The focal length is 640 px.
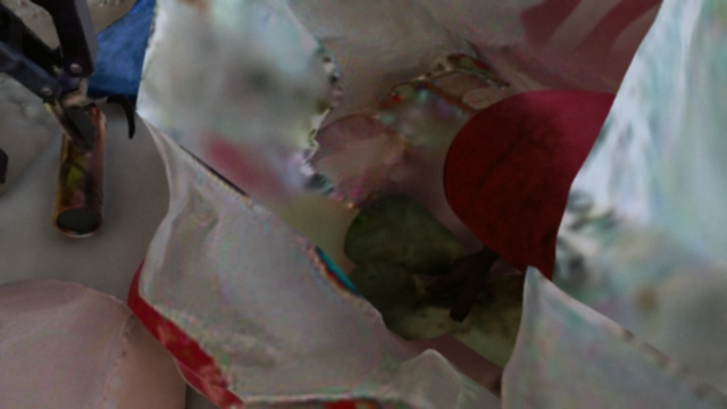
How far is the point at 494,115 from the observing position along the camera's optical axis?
22.9 cm

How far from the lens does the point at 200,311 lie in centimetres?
24.5

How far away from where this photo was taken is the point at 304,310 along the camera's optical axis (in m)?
0.247

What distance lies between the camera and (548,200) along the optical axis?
20.9cm

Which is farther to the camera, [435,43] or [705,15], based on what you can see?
[435,43]

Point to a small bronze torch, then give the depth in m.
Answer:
(76, 182), 0.354 m

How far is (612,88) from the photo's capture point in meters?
0.324

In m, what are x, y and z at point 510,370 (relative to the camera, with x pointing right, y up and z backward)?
(0.026, -0.030, -0.115)

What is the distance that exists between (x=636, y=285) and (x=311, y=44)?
292 millimetres

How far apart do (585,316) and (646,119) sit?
32 mm

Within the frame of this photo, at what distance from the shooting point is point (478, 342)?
0.252m

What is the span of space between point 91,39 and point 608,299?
0.932 feet

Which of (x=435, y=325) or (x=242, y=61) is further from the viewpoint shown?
(x=242, y=61)

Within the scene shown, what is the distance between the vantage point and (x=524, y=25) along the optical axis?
0.321m

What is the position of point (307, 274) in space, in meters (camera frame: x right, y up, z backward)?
(-0.022, -0.027, -0.250)

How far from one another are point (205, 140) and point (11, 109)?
17.0cm

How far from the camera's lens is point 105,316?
0.901 feet

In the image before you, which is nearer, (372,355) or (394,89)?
(372,355)
